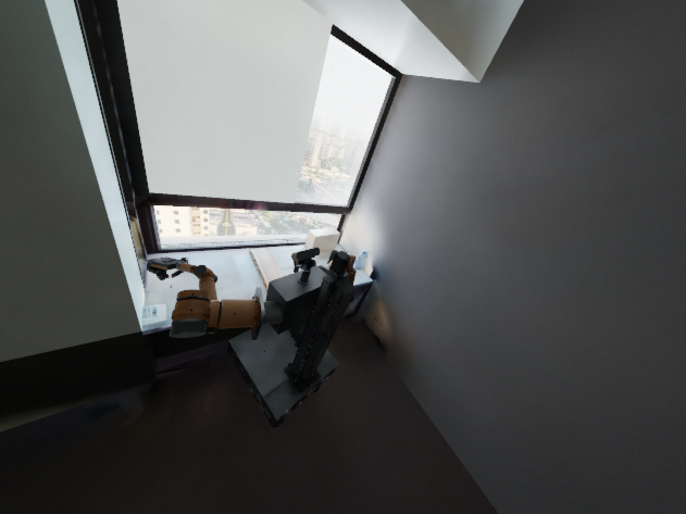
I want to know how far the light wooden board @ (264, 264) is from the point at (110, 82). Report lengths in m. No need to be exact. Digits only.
1.3
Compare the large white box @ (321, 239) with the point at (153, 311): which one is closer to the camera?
point at (153, 311)
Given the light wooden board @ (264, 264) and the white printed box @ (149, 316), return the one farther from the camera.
light wooden board
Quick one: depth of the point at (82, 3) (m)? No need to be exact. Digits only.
0.8
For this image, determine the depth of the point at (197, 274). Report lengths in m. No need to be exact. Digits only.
1.2
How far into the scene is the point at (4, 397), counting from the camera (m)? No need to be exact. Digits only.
1.0
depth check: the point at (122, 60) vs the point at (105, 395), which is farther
point at (105, 395)
